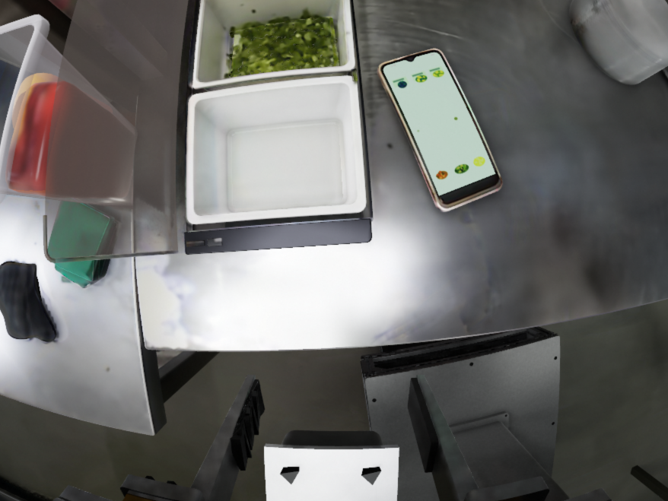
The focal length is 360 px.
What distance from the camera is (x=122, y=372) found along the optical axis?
39.6 cm

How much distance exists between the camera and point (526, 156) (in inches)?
13.40

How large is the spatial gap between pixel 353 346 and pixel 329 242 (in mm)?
135

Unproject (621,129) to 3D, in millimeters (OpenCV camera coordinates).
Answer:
(363, -151, 337)

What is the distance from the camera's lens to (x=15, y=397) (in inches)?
15.82

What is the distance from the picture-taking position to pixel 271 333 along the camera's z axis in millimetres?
348

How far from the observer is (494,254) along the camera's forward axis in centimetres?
34.3

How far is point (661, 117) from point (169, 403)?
161.3cm

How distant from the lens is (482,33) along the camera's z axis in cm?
33.8

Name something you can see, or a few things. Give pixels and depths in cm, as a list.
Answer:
- round whitish container (650,29): 24.9 cm
- white rectangular container (266,151): 32.2 cm
- smartphone (459,143): 33.1 cm
- dark rag (26,312): 38.2 cm

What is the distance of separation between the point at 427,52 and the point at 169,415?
1.44 meters

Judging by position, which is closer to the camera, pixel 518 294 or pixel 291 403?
pixel 518 294

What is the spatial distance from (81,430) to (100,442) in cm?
11.8

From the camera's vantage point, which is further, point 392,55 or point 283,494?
point 392,55

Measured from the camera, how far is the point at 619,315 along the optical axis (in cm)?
118.4

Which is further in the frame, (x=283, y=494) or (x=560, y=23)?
(x=560, y=23)

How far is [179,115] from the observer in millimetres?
345

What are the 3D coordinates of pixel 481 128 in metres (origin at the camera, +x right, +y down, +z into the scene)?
(0.154, -0.127, 0.340)
